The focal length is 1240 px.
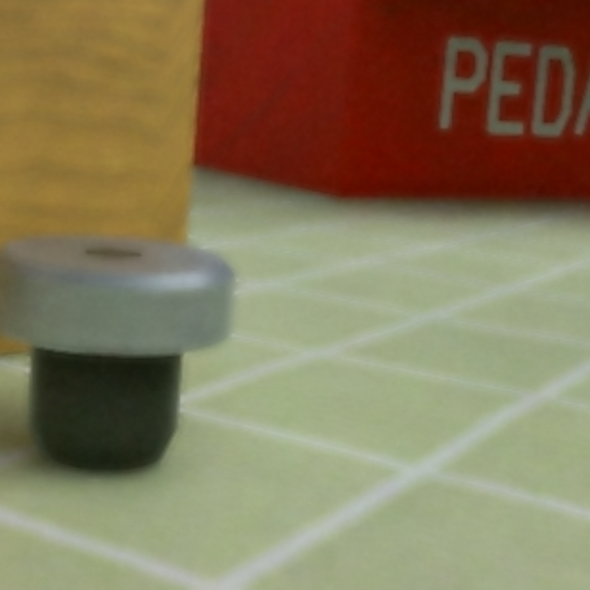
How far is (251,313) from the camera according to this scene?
9.79 inches

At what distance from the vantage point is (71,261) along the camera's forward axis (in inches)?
5.58

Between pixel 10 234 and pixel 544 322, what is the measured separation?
12.1cm

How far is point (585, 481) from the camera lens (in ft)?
0.53

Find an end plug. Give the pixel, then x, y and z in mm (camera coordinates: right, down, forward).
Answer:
(104, 353), at (-21, 6, 137)

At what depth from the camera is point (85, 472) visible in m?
0.15

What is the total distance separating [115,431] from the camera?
0.475ft

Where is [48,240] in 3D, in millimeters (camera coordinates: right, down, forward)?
(-31, -7, 155)

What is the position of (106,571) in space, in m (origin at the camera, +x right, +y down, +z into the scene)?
(-0.018, 0.027, 0.121)

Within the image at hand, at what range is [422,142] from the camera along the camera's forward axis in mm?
480

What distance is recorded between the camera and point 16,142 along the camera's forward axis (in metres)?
0.19

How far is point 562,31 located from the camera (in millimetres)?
510
